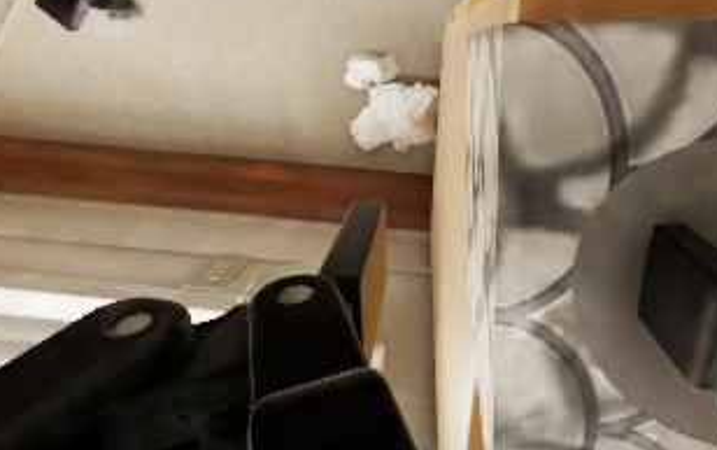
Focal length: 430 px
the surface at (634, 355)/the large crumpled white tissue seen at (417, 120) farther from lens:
the large crumpled white tissue seen at (417, 120)
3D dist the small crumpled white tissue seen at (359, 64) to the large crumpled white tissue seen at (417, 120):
6.5 in
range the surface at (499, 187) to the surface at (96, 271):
37.8 in
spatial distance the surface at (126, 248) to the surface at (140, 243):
1.0 in
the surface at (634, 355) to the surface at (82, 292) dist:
34.2 in
